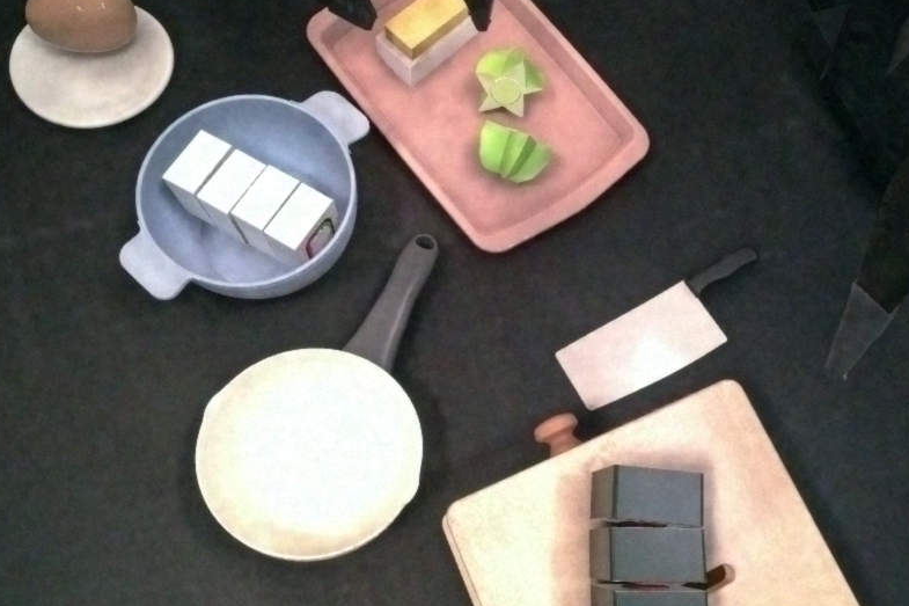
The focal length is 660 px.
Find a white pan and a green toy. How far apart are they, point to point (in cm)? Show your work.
White pan: pixel (339, 422), depth ≈ 38.8 cm
Green toy: pixel (501, 146), depth ≈ 42.0 cm
Offset in the image plane ≈ 19.6 cm
Depth offset = 42.0 - 38.8 = 3.2 cm
Straight-line distance = √(offset in the image plane² + depth offset²) = √(19.6² + 3.2²) = 19.9 cm
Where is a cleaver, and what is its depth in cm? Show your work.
Pixel: (665, 322)
Edges: (653, 298), (690, 363)
Apparent span = √((690 - 653)² + (363 - 298)²) = 75 px
Physical span ≈ 4.8 cm
Depth = focal length × physical span / apparent span = 660 × 4.8 / 75 = 42.2 cm
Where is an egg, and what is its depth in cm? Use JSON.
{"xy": [81, 28], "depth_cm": 40.6}
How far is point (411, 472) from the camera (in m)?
0.367
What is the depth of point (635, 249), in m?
0.443
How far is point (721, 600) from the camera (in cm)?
27.9
